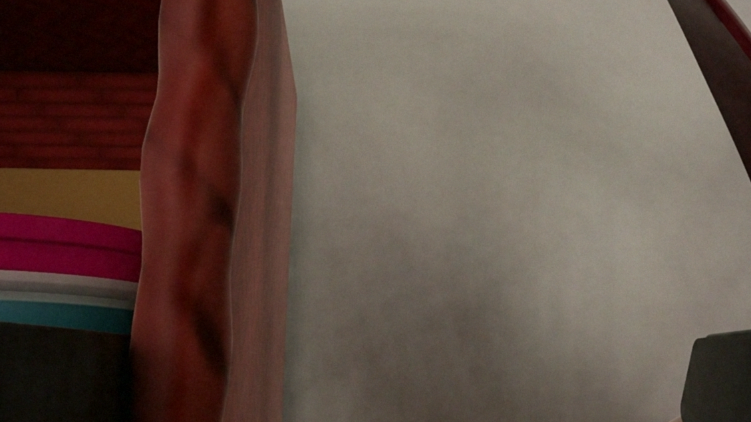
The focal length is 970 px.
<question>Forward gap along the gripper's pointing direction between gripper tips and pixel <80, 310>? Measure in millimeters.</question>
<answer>61 millimeters from the fingertips.</answer>
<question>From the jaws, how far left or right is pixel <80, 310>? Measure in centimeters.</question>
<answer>For pixel <80, 310>: 6.6 centimeters left.</answer>
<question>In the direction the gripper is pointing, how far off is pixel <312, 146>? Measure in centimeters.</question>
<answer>Pixel <312, 146> is 17.1 centimeters ahead.</answer>
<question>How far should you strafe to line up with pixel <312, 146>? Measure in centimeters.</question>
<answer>It's 3.3 centimeters left.</answer>
